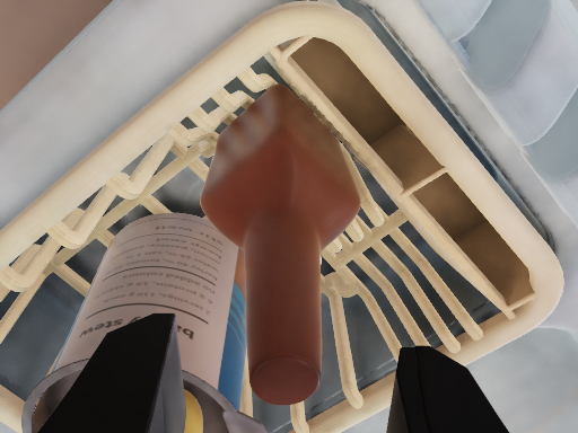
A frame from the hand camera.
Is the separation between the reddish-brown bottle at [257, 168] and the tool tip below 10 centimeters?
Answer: yes
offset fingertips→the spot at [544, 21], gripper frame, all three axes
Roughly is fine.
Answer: right by 6 centimeters, up by 6 centimeters and forward by 6 centimeters
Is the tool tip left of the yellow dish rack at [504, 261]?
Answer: yes
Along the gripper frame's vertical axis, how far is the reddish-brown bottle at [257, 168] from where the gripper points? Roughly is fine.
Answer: up by 2 centimeters
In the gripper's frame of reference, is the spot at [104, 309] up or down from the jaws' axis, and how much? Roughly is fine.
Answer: down by 3 centimeters
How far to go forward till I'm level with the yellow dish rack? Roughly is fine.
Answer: approximately 9 centimeters
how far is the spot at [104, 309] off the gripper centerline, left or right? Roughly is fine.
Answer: left by 6 centimeters
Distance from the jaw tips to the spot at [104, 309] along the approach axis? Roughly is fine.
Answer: approximately 7 centimeters
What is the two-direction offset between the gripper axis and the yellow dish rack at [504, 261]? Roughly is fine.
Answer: right by 7 centimeters and down by 3 centimeters
